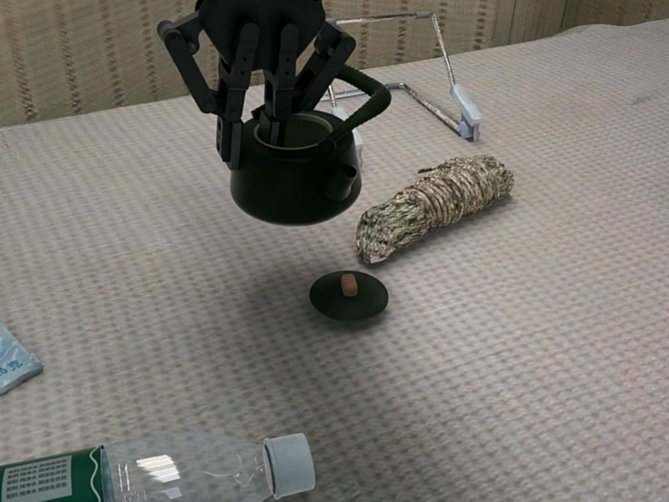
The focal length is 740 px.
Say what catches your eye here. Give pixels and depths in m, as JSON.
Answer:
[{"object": "dark green teapot lid", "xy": [338, 291], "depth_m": 0.564}]

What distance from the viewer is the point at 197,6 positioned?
1.526 ft

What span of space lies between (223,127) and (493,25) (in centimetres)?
78.2

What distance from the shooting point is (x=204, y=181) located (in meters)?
0.73

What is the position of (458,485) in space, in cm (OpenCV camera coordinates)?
(7.4, 14.0, 44.4)

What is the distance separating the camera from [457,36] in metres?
1.16

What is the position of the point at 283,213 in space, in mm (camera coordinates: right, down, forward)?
(-36, -26, 518)

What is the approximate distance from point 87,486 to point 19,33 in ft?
2.18

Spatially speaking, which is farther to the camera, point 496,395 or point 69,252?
point 69,252

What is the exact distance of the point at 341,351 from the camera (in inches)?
21.20

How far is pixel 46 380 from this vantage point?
50.9 centimetres

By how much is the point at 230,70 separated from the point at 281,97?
1.52 inches

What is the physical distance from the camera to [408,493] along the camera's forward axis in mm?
439

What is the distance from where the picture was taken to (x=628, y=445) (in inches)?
18.62

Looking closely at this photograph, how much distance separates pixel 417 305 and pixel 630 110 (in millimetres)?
469

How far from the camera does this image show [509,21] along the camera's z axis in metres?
1.16

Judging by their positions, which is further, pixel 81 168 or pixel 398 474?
pixel 81 168

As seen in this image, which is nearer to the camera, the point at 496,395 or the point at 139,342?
the point at 496,395
